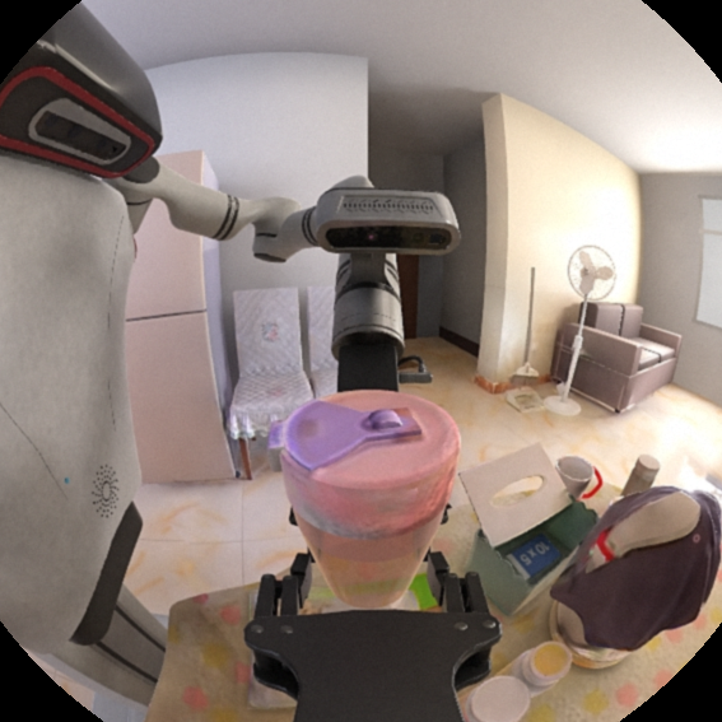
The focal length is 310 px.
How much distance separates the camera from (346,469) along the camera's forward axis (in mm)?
102

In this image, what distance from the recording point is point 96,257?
154 millimetres

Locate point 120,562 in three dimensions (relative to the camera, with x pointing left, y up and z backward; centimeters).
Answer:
(22.3, -18.9, -18.3)

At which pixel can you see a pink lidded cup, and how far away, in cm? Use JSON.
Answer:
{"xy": [367, 585], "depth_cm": 12.0}

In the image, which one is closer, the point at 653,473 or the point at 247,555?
the point at 653,473

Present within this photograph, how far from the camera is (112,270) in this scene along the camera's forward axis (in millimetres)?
184

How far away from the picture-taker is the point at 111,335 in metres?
0.187

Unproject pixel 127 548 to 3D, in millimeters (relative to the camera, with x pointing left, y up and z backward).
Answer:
(228, -186, -204)

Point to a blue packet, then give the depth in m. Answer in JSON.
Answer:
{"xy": [541, 548], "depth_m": 0.345}

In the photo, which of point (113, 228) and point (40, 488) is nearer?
point (40, 488)

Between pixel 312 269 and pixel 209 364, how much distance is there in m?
0.966

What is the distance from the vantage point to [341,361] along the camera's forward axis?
0.222 meters

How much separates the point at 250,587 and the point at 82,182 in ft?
1.515

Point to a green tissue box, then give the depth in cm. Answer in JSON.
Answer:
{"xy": [506, 590], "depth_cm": 26.7}

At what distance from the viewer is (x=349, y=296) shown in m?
0.238

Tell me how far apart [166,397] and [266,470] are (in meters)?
0.719

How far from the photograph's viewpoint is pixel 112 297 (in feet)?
0.617

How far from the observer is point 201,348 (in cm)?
129.5

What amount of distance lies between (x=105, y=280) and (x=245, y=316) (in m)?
1.643
